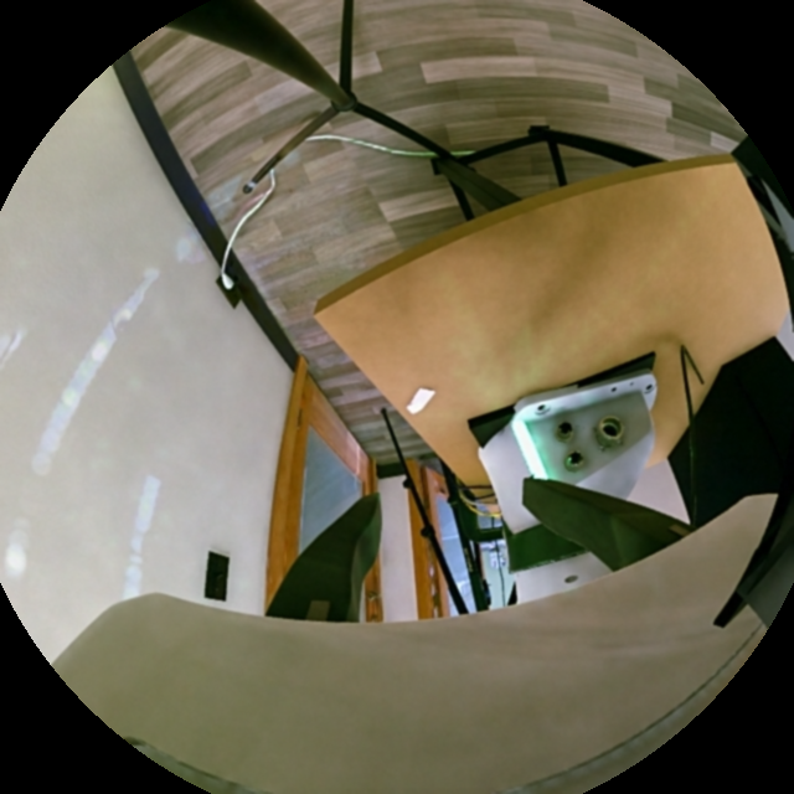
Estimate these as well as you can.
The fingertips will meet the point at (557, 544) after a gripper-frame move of 0.102 m to the right, 0.067 m down and 0.051 m forward.
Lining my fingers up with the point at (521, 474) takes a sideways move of 0.084 m to the right.
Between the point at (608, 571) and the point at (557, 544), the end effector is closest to the point at (557, 544).
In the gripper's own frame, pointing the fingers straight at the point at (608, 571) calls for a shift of 0.143 m to the right and 0.089 m down.
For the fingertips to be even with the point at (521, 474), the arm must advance 0.100 m.
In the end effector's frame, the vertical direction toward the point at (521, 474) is down.
